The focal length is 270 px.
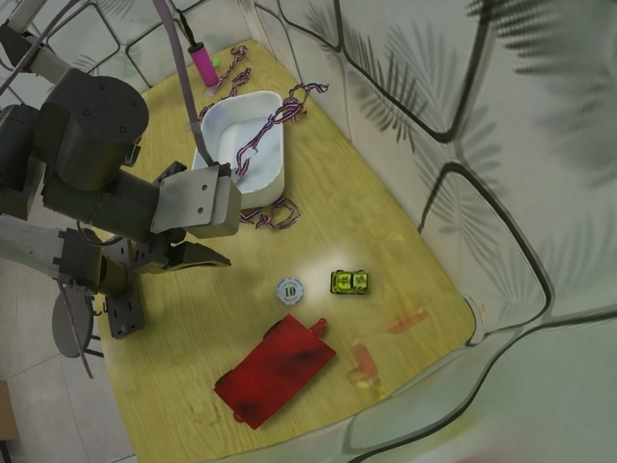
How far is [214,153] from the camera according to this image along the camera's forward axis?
1.635 ft

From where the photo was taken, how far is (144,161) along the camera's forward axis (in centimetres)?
55.2

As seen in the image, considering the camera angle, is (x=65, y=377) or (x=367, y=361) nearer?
(x=367, y=361)

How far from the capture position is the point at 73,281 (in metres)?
0.268

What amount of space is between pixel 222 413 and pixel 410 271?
350 mm

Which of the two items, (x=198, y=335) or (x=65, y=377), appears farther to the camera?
(x=65, y=377)

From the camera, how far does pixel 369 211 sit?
0.420 metres

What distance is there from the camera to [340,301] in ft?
1.215

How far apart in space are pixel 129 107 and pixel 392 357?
1.282ft

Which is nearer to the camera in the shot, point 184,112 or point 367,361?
point 367,361

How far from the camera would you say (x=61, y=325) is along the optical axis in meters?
0.703

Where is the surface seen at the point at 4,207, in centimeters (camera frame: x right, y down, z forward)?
(-23.1, -1.8, 11.0)

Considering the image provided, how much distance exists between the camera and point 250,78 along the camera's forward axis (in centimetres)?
61.8

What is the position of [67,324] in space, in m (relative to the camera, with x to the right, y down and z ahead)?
(-0.922, 0.356, 0.701)

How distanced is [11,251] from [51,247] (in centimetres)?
6.3

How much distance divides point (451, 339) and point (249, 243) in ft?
1.120

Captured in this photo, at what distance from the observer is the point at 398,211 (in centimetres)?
41.4
